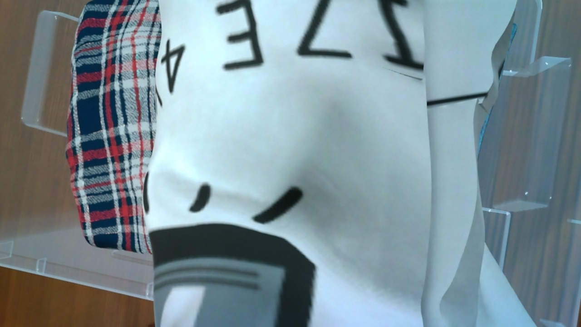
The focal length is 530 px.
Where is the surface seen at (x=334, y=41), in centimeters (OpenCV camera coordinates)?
(0.7, -1.9, 8.3)

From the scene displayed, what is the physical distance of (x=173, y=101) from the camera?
0.100 meters

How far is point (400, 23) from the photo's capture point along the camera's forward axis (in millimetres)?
87

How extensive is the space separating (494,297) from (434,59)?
0.098m

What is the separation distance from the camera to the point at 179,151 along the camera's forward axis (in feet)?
0.329

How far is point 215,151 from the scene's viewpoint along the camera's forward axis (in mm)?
95

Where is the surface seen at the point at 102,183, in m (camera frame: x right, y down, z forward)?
(-0.125, 0.013, 0.356)

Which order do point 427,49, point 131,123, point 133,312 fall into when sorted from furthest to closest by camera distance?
point 133,312, point 131,123, point 427,49

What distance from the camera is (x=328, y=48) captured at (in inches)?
3.27

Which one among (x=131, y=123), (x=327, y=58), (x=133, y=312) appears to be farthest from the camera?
(x=133, y=312)

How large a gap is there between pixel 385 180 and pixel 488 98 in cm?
3.6

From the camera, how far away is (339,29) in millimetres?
83

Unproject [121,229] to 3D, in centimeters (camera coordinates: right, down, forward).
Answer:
(-11.1, 4.3, 35.2)

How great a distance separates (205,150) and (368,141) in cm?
3.0

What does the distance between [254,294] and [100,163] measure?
0.297 m

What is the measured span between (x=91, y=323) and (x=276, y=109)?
0.458 meters

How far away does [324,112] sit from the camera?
0.085 m

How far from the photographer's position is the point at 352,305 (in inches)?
3.36

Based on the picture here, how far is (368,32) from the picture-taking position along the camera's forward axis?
8.4cm

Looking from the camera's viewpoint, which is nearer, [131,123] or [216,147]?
[216,147]

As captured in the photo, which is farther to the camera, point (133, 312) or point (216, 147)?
point (133, 312)

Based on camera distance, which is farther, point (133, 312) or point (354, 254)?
point (133, 312)

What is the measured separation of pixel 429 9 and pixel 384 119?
0.136 ft
